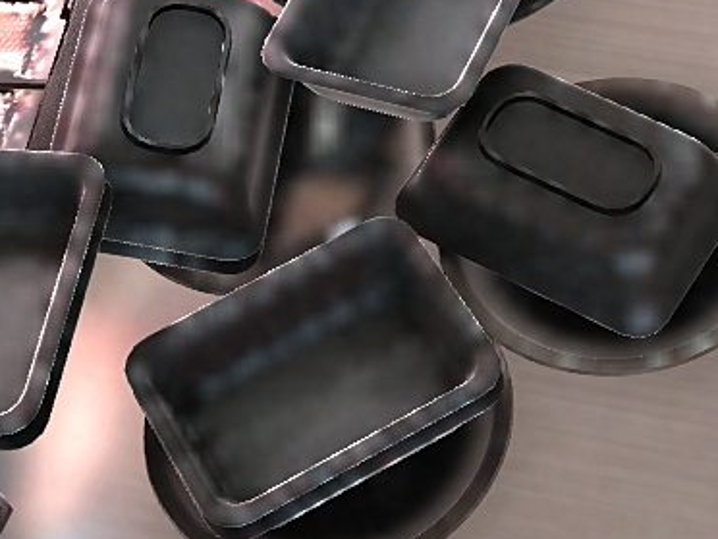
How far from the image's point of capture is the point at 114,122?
2.220ft

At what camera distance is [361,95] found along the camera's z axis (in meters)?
0.68

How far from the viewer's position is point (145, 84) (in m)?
0.69

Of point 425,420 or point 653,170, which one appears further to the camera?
point 653,170

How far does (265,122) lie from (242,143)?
2.0 centimetres

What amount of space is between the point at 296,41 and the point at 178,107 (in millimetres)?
46

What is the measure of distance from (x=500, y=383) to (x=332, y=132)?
0.12m

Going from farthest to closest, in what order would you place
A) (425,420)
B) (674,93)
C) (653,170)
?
(674,93) > (653,170) > (425,420)

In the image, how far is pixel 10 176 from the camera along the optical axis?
669 millimetres

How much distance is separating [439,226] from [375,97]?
0.141 ft

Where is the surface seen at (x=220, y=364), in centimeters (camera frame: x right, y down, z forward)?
(-4.0, 2.7, 66.4)

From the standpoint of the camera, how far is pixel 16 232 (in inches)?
26.61

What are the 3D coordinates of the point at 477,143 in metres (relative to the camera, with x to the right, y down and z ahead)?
(0.035, -0.037, 0.676)

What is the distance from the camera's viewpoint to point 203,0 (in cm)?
70.4

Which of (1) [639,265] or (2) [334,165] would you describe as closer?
(1) [639,265]

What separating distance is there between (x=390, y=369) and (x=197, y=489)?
0.07 m

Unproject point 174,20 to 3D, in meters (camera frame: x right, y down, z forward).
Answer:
(-0.056, -0.076, 0.699)

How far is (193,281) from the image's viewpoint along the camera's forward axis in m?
0.72

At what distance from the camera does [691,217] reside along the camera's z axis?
665 mm

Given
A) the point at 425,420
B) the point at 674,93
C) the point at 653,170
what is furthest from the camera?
the point at 674,93

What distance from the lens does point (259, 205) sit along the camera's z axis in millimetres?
690

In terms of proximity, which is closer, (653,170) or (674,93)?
(653,170)

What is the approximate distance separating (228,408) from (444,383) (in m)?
0.06
